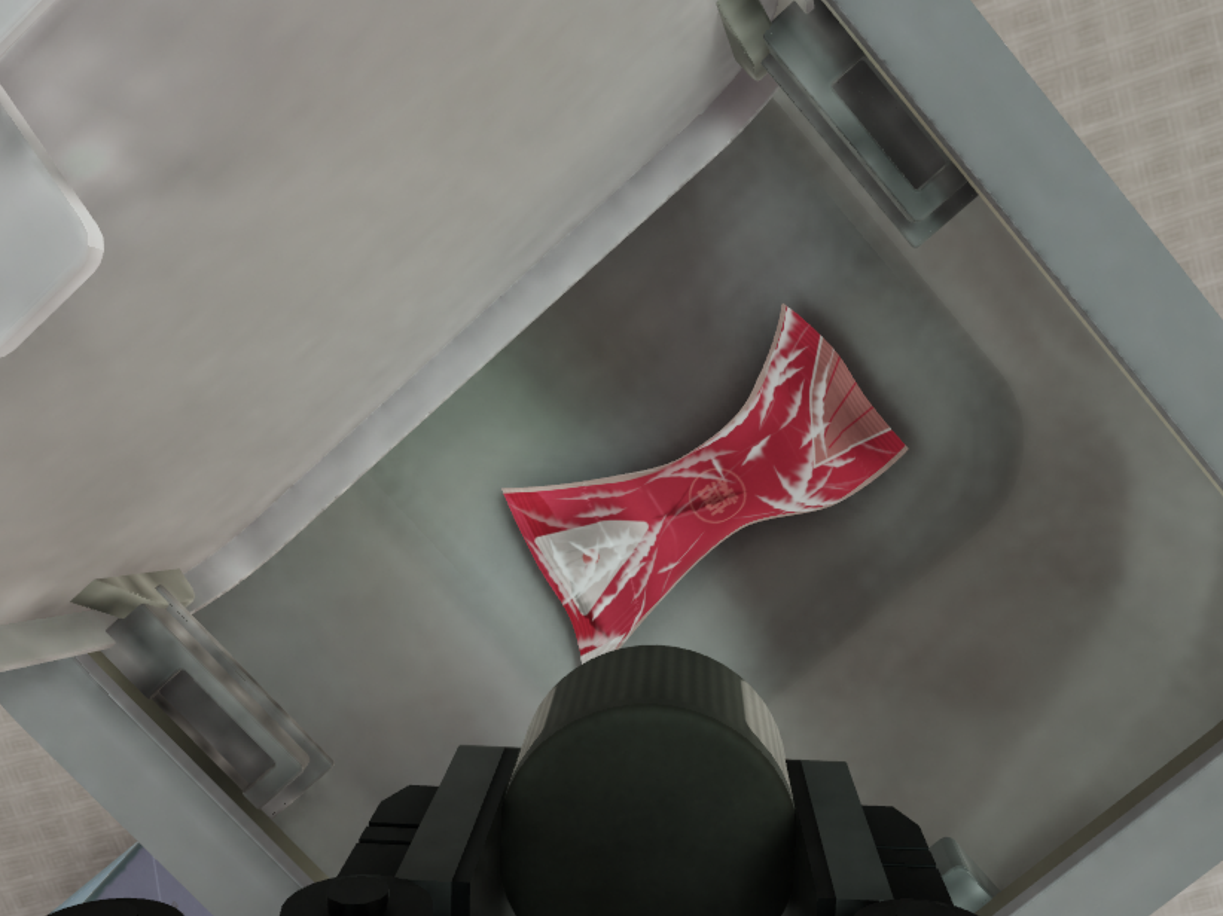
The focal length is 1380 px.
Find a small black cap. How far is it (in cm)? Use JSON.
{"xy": [668, 741], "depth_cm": 13.5}
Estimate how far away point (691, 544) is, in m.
0.313
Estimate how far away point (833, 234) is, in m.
0.314
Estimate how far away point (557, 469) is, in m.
0.327
